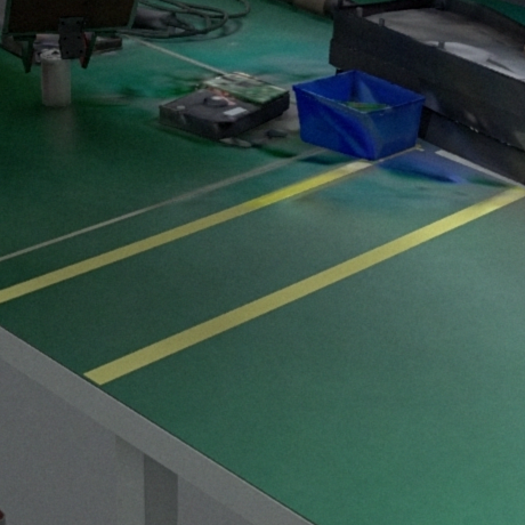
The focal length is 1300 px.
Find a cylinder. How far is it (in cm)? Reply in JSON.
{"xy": [49, 61], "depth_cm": 156.0}
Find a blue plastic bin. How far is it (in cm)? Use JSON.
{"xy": [322, 128], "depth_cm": 151.4}
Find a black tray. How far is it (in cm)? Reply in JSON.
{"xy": [339, 56], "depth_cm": 162.6}
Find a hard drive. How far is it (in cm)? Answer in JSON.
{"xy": [229, 101], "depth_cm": 157.3}
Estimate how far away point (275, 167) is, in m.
1.47
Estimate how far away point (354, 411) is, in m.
1.04
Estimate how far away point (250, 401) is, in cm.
104.7
